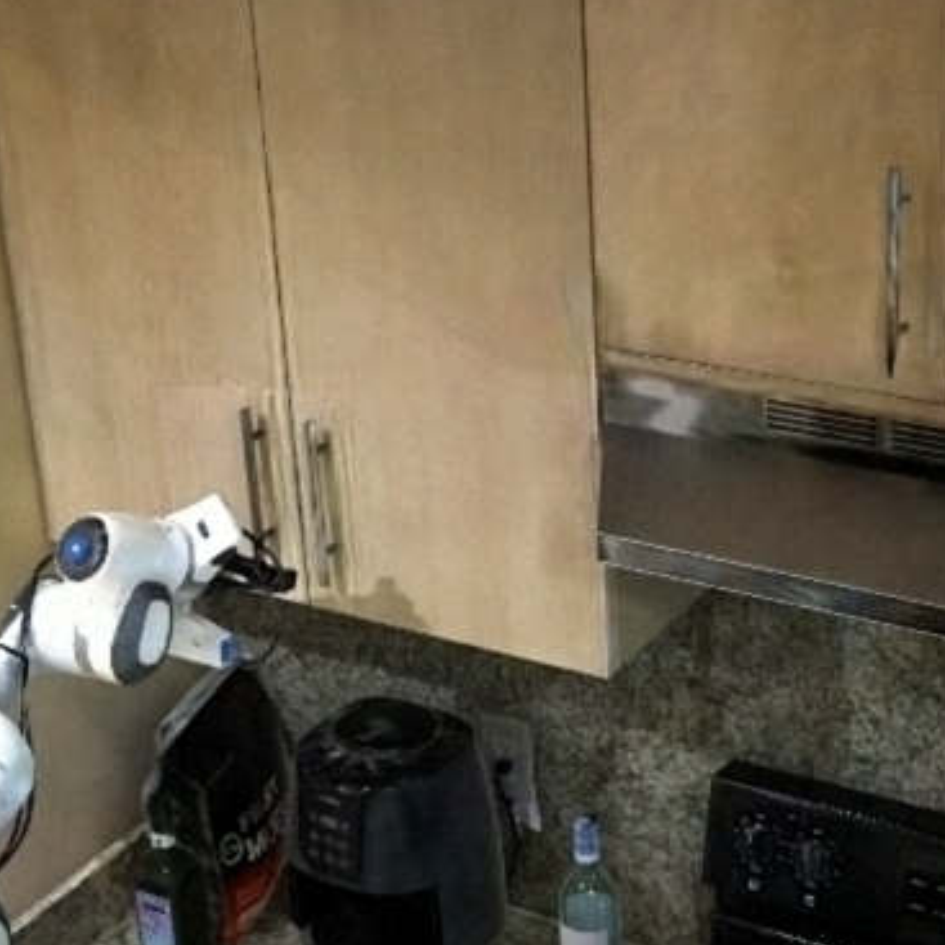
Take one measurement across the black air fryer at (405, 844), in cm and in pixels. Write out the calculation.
Real size ≈ 27.6 cm
Edges: (286, 856), (499, 835)
Size in pixels = sqrt((499 - 286)^2 + (856 - 835)^2) = 214 px
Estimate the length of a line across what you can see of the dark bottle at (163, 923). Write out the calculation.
Real size ≈ 9.2 cm
Edges: (139, 926), (210, 918)
Size in pixels = sqrt((210 - 139)^2 + (926 - 918)^2) = 71 px
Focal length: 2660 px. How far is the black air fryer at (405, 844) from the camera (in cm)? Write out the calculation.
Distance = focal length * real size / size in pixels = 2660 * 27.6 / 214 = 343.1 cm
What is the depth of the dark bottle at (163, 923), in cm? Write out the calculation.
Distance = focal length * real size / size in pixels = 2660 * 9.2 / 71 = 344.7 cm
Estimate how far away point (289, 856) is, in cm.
343.2
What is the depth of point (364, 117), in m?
2.807
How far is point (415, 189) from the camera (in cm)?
280.8
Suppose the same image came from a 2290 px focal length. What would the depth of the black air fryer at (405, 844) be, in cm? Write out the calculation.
Distance = focal length * real size / size in pixels = 2290 * 27.6 / 214 = 295.3 cm
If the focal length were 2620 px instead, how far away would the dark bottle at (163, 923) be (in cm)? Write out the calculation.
Distance = focal length * real size / size in pixels = 2620 * 9.2 / 71 = 339.5 cm
